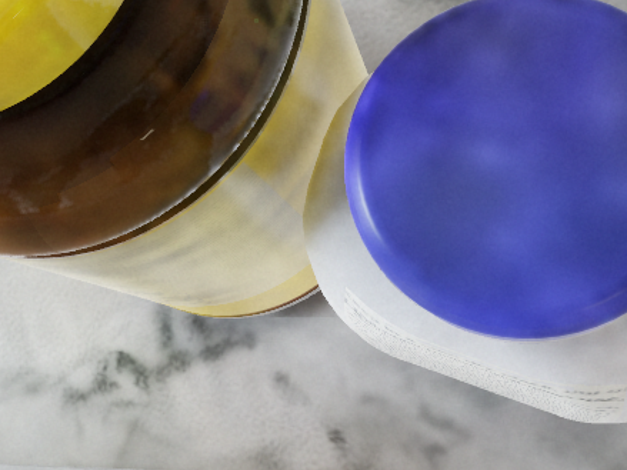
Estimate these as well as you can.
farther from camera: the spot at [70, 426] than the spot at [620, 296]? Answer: Yes.
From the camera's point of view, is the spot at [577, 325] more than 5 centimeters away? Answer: Yes.
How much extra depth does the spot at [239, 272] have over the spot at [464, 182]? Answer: 7.6 centimeters.
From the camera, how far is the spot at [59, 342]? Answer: 25.9 centimeters.
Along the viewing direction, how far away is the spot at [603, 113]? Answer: 10.8 centimeters.
